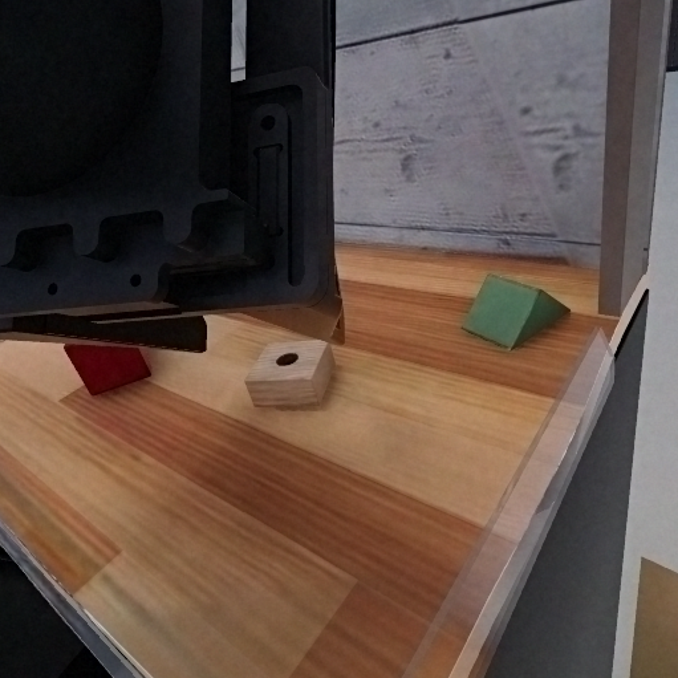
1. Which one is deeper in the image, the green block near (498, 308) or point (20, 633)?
Point (20, 633).
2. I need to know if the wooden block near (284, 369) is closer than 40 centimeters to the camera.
Yes.
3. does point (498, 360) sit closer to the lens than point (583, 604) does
Yes.
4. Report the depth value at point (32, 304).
10.5 centimeters.
